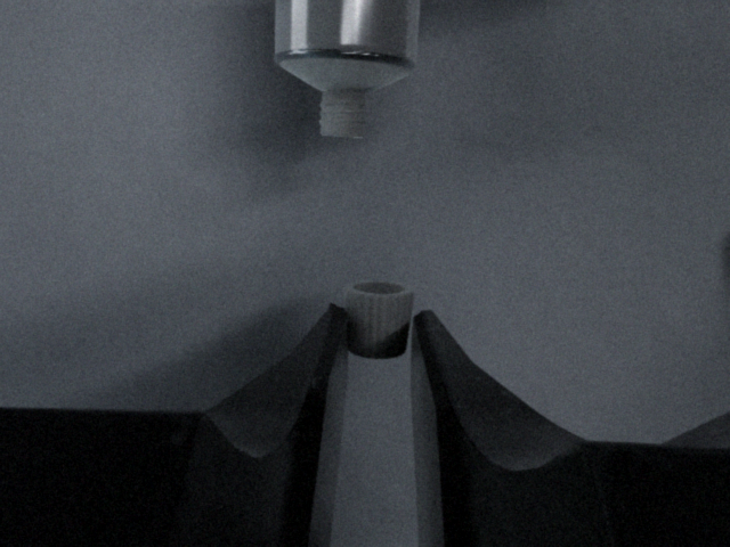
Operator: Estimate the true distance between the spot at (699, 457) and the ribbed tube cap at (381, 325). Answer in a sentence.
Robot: A string stretched from the spot at (699, 457) to the ribbed tube cap at (381, 325) would measure 10.4 cm.
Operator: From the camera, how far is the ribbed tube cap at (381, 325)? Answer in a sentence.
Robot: From where the picture was taken, the ribbed tube cap at (381, 325) is about 13.9 cm away.
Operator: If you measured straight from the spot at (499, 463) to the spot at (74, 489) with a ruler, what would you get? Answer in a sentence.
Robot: The direct distance between the spot at (499, 463) and the spot at (74, 489) works out to 4.2 cm.
